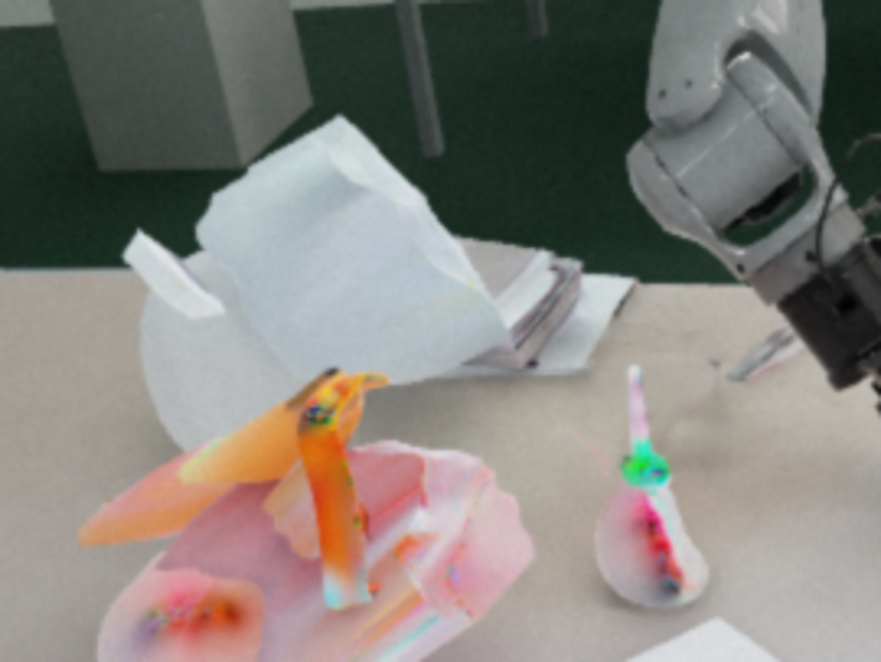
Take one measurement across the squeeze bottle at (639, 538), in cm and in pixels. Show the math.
Actual size ~ 8.4 cm
Edges: (613, 486), (673, 605)
Size in the image = sqrt((673 - 613)**2 + (605 - 486)**2) = 133 px
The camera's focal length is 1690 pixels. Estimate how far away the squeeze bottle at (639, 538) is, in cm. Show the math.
Depth = focal length * actual size / size in the image = 1690 * 8.4 / 133 = 106.7 cm
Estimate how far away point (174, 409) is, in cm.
124.5
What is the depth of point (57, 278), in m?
1.678
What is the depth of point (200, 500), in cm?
99.6
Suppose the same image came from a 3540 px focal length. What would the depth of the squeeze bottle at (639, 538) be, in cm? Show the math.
Depth = focal length * actual size / size in the image = 3540 * 8.4 / 133 = 223.6 cm
